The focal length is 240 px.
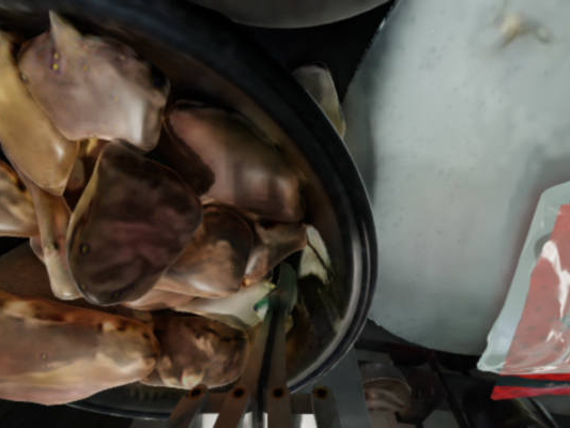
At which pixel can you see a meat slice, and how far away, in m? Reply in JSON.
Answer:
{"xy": [64, 64], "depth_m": 0.092}

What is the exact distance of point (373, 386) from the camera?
105.3 centimetres

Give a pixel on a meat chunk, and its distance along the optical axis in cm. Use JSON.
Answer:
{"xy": [76, 348], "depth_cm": 14.2}

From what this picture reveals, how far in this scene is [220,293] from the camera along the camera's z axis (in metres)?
0.147

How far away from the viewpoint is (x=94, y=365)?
145mm

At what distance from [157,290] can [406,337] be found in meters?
0.235

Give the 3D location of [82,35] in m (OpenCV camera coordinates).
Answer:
(-0.072, -0.064, 0.089)

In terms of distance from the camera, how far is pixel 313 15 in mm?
78

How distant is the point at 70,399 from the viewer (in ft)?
0.518

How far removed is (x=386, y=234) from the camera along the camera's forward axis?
0.593 ft

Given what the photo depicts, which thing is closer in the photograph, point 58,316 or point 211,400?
point 211,400

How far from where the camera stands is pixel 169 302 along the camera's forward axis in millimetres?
170

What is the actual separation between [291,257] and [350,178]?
10.6cm

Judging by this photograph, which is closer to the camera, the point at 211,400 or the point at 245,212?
the point at 211,400

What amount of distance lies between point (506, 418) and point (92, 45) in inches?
59.96

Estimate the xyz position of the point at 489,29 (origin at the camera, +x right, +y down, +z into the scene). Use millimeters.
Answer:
(110, -99, 120)

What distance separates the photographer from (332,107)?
0.132 metres

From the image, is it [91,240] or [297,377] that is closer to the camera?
[91,240]

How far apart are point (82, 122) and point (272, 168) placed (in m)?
0.082
